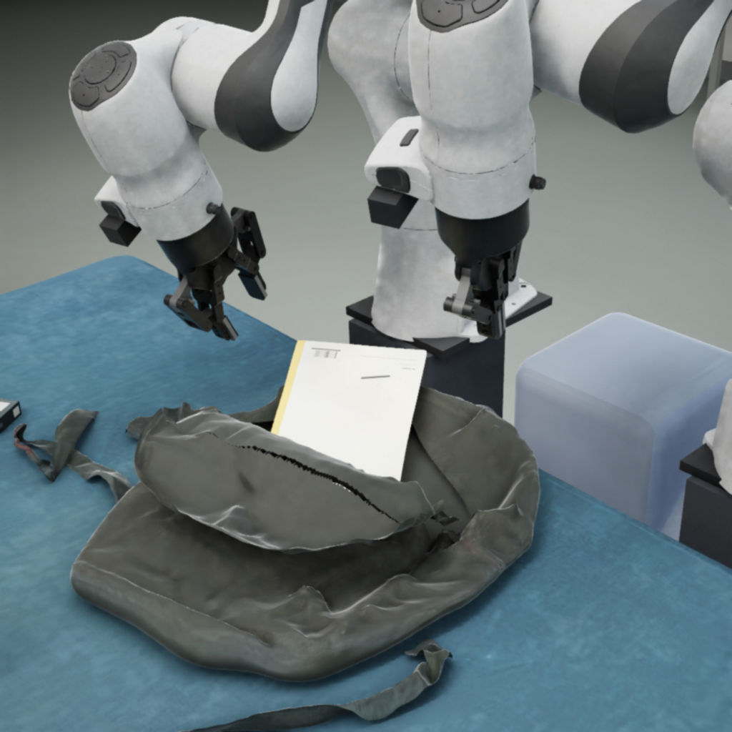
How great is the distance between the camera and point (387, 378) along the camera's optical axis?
1265 millimetres

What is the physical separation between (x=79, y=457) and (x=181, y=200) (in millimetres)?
307

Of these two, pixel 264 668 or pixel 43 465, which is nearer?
pixel 264 668

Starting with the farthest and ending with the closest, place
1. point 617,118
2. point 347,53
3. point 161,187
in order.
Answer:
point 347,53, point 161,187, point 617,118

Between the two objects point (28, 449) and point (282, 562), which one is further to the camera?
point (28, 449)

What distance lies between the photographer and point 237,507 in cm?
103.4

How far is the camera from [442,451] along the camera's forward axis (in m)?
1.225

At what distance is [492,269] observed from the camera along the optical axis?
982mm

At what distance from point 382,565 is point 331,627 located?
10.7 cm

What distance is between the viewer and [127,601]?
994mm

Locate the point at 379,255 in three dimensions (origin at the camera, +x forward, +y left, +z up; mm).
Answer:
(1481, -17, 136)

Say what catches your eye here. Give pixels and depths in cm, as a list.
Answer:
- dark backpack [219,502]: 105.4 cm

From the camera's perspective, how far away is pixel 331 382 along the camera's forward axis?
1.267 metres

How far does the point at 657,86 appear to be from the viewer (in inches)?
32.30

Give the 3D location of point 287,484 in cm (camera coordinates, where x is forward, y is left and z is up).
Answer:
(104.4, 6.8, -10.3)

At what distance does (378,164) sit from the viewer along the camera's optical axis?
934 millimetres

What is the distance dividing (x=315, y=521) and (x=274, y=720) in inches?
7.10

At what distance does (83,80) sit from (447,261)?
1.707 feet
